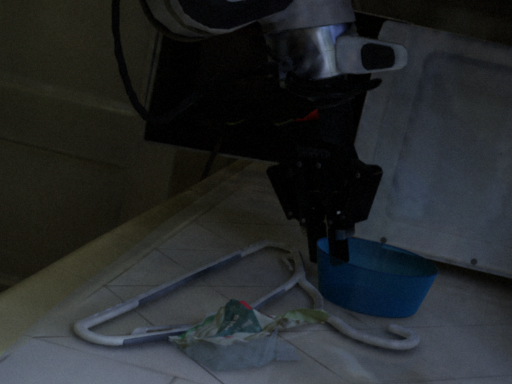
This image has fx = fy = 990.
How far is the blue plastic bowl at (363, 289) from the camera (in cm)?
91.2
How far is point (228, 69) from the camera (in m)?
1.456
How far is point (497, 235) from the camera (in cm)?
110.5
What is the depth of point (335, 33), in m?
0.899
